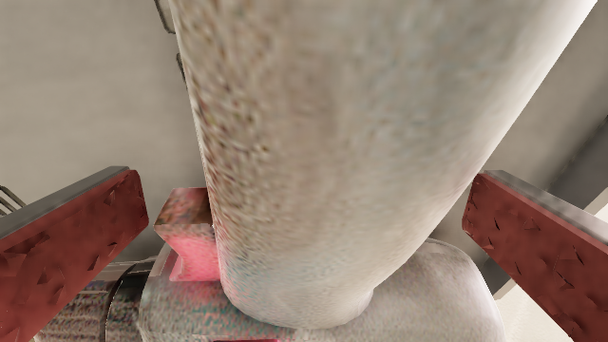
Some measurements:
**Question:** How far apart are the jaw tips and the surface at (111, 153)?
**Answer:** 74 millimetres.

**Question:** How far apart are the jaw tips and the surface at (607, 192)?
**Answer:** 97 millimetres.

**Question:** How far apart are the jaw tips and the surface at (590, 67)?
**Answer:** 85 millimetres.

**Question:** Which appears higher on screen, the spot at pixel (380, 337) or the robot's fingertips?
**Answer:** The robot's fingertips.

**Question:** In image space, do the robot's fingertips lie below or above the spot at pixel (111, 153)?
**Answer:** Below.

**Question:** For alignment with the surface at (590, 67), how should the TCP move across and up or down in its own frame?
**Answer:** 77 millimetres to the right / 33 millimetres up.

